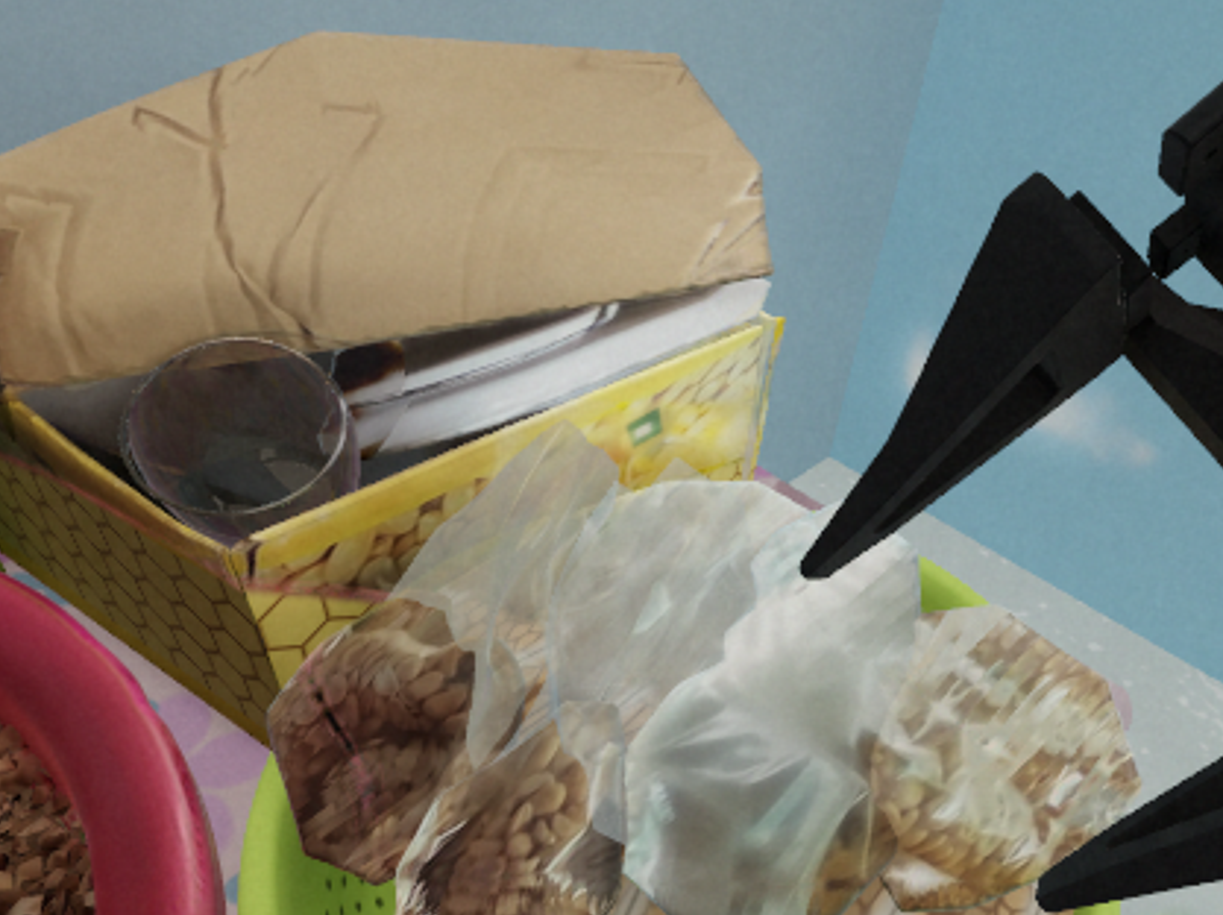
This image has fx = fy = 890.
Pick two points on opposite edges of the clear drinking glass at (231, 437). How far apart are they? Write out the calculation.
Real size: about 8.6 cm
Endpoints: (138, 481), (339, 388)
Size in pixels = sqrt((339 - 138)^2 + (481 - 388)^2) = 221 px
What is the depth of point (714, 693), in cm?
26.7
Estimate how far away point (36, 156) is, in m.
0.369
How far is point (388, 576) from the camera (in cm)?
42.0
